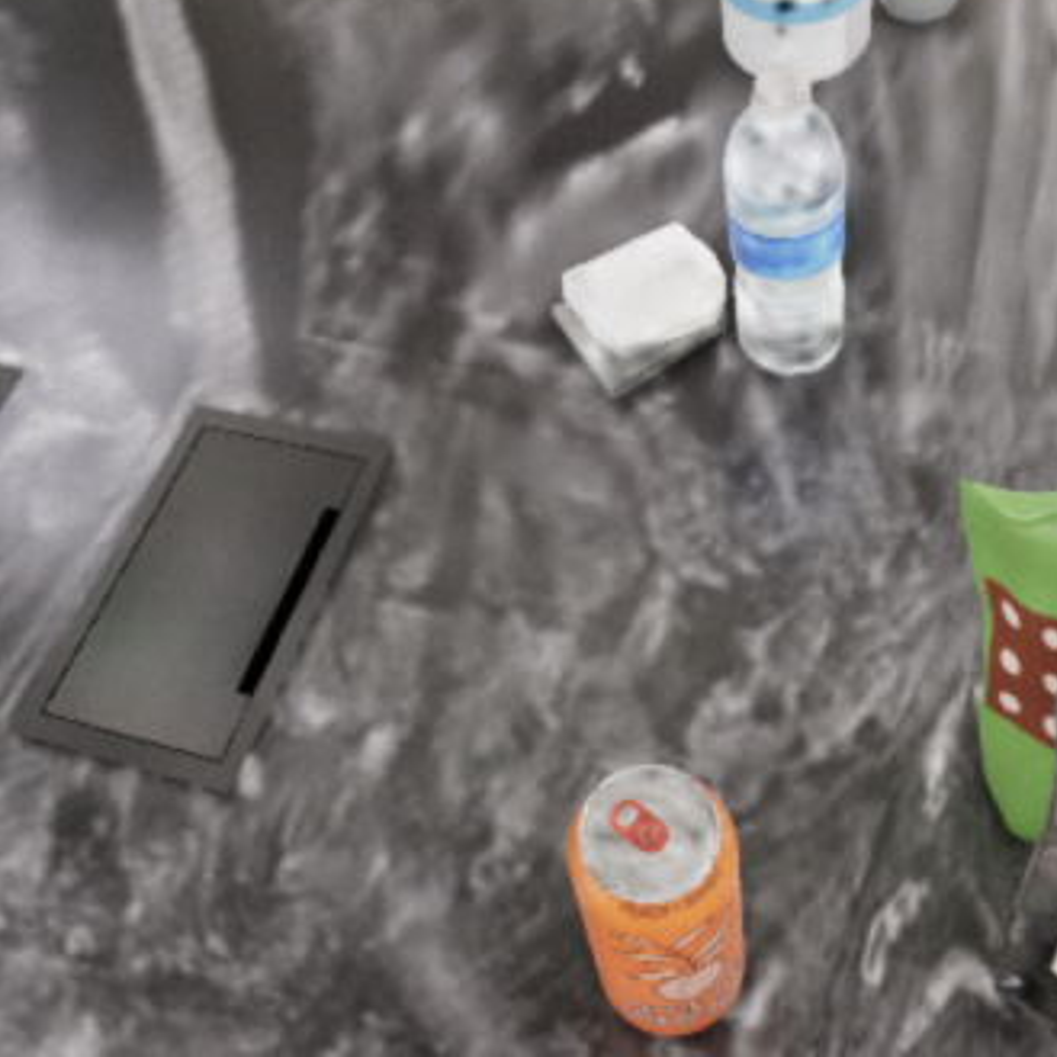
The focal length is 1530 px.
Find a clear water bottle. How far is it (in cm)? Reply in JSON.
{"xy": [801, 187], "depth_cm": 78.7}
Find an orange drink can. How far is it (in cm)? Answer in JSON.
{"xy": [637, 862], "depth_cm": 58.2}
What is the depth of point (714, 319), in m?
0.927
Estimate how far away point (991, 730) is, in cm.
70.8
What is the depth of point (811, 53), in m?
1.043
